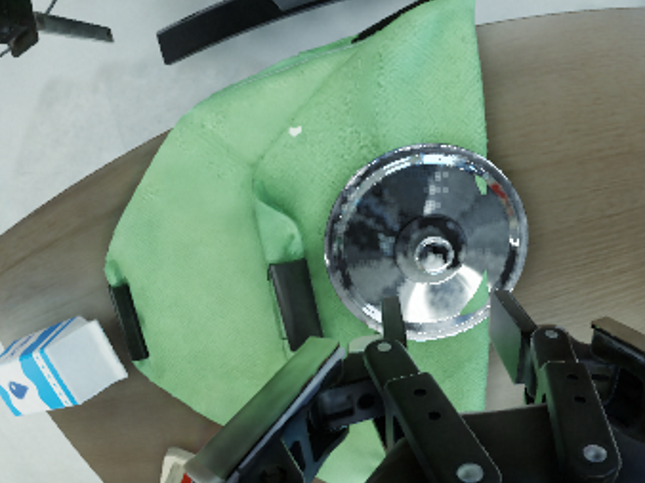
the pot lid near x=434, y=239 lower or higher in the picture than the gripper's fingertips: higher
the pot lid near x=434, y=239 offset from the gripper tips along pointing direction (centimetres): 2.4
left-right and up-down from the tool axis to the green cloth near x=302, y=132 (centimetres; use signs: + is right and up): (-5.9, 7.1)
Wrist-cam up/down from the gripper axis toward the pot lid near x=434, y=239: up
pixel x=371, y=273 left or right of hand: left
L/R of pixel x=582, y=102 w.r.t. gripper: right
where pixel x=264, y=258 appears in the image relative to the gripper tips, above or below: above
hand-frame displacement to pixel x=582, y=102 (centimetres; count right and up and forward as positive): (7.4, 9.2, 4.2)
